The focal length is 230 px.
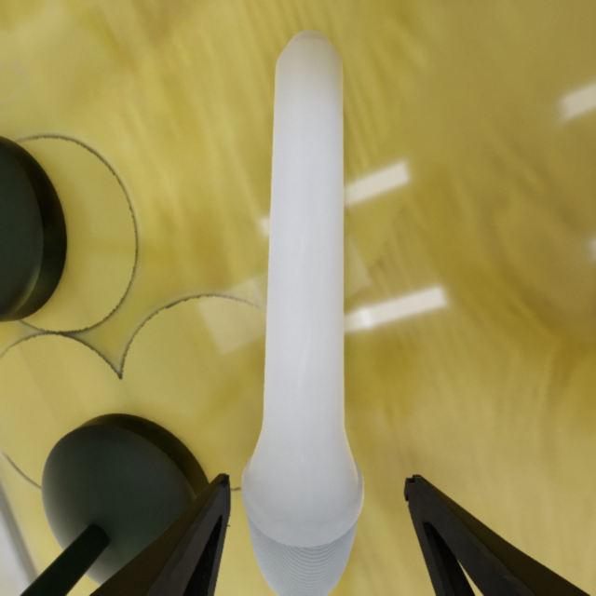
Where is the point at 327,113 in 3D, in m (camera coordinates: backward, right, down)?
(-0.081, 0.010, -0.066)

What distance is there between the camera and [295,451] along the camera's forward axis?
82mm

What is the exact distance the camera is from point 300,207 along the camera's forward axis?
8.1 cm

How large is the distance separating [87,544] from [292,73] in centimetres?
23.6

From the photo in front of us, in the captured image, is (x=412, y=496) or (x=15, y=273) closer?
(x=412, y=496)

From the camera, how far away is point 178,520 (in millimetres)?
68

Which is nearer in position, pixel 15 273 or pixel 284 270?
pixel 284 270

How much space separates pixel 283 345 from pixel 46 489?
19.1 cm

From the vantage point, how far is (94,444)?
0.431 ft

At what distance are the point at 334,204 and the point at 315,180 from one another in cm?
1.1

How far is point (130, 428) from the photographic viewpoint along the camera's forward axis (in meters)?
0.13

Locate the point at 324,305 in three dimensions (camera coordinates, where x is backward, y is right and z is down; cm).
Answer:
(-8.2, 1.0, 0.3)

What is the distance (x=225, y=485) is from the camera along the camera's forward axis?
8.9 cm

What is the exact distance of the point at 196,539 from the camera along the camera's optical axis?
63 millimetres

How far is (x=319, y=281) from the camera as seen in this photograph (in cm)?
8.2

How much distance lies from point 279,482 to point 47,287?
0.17 metres

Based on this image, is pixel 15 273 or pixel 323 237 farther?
pixel 15 273

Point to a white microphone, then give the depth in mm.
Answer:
[304,344], 81 mm
